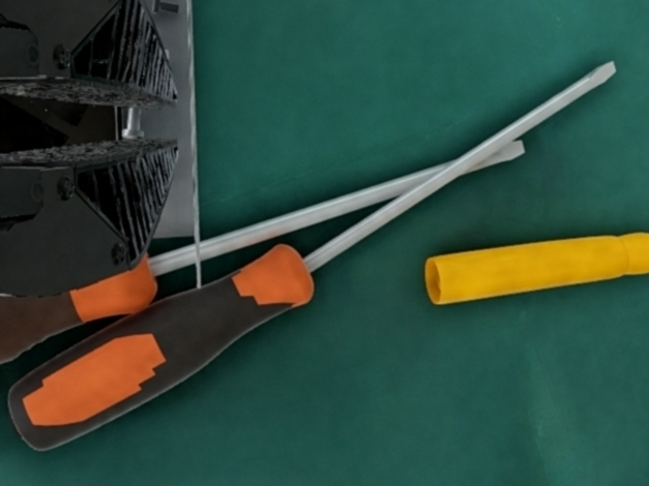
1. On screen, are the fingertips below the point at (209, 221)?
No.
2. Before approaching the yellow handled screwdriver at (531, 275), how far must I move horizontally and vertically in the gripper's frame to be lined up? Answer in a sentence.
You'd move 113 mm to the right and 59 mm down.
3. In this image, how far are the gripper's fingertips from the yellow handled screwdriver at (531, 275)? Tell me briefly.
Roughly 150 mm.
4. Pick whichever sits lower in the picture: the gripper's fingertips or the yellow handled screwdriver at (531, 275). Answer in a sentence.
The yellow handled screwdriver at (531, 275) is lower in the picture.
